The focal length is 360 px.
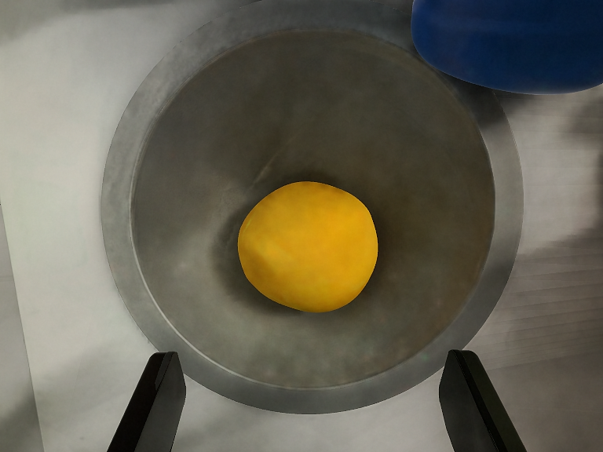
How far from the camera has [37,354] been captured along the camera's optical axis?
0.493ft

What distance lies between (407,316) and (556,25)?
0.12 metres

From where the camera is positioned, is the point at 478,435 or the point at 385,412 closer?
the point at 478,435

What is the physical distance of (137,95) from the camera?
0.13m

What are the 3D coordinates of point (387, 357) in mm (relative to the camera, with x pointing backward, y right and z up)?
(-155, 37, -57)

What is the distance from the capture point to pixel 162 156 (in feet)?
0.50

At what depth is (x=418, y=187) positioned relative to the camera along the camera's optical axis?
0.17 m

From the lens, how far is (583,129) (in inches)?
5.31

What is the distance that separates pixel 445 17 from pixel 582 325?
0.433 ft

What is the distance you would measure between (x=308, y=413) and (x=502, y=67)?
0.14 m

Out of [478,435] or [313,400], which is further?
[313,400]

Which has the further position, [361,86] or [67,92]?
[361,86]

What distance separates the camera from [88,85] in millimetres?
136

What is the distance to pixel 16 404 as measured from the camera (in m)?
0.14

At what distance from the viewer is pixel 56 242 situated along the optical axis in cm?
14.4

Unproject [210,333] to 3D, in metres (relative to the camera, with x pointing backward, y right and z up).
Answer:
(-0.160, -0.041, -0.048)

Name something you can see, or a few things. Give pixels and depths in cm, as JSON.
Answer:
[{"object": "yellow ball", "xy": [312, 249], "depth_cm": 14.3}]

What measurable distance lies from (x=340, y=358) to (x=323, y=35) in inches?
5.39
